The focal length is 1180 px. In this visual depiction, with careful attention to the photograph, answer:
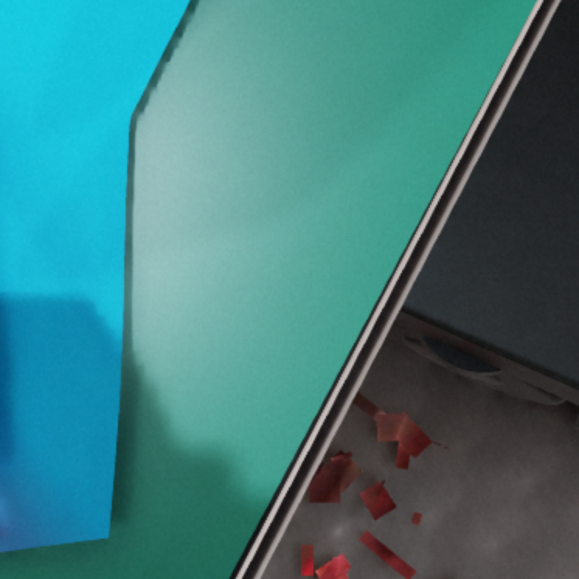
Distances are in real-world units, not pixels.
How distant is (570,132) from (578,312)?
0.341ft

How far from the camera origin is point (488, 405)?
0.949 metres

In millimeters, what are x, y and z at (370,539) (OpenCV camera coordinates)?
(65, 199, 937)

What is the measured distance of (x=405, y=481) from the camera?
0.945 metres

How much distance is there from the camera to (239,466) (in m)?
0.220

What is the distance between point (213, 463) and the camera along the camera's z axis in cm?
22.1

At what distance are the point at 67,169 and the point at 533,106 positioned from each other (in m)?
0.506

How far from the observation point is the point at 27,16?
23.4 centimetres

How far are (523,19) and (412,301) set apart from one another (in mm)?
456

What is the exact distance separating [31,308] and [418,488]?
29.54 inches

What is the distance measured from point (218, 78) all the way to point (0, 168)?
4.6 centimetres

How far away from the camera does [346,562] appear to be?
3.062ft

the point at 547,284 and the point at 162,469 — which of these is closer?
the point at 162,469

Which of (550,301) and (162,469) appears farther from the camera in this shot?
(550,301)

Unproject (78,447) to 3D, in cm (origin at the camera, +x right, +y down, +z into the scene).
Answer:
(-4.0, 3.0, 22.0)

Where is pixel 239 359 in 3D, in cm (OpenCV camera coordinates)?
(-0.9, 1.3, 22.3)

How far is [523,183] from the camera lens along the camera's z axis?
0.686m

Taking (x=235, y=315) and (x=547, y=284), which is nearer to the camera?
(x=235, y=315)

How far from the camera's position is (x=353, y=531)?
3.089ft

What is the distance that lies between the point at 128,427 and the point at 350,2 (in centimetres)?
9.2

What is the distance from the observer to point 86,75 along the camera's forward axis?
23.1cm
